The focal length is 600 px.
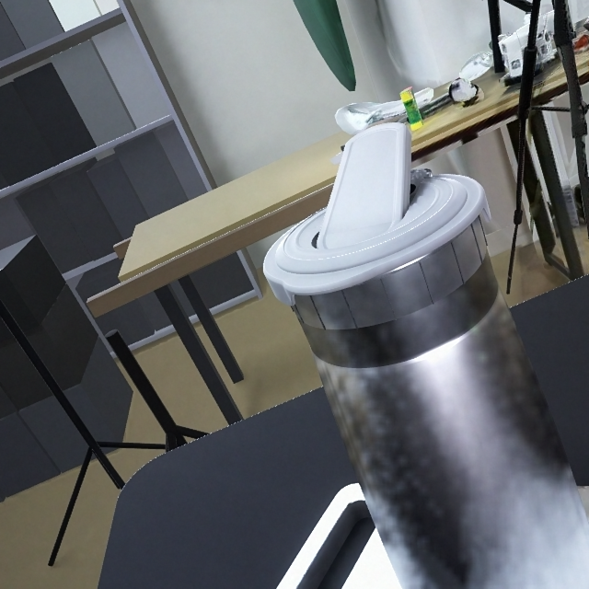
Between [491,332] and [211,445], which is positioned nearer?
[491,332]

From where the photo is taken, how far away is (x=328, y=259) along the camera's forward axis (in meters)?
0.203

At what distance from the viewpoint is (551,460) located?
24.0cm

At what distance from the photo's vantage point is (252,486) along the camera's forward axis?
0.526 m

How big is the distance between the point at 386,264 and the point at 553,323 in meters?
0.430

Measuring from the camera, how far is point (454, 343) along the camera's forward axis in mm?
208

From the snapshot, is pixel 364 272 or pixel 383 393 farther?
pixel 383 393

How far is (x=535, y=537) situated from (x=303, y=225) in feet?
0.509

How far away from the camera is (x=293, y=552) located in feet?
1.453

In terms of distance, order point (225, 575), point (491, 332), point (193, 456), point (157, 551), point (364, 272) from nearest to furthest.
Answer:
point (364, 272)
point (491, 332)
point (225, 575)
point (157, 551)
point (193, 456)

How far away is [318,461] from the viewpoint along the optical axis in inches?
20.50

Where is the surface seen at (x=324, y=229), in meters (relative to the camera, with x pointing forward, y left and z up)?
(0.230, -0.011, 0.025)

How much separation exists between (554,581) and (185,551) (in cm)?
32.2

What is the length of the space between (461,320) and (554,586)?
0.427ft

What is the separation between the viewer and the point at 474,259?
0.207 m

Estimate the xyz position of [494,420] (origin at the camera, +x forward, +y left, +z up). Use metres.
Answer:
(0.220, -0.073, -0.046)

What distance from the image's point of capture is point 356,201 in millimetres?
229
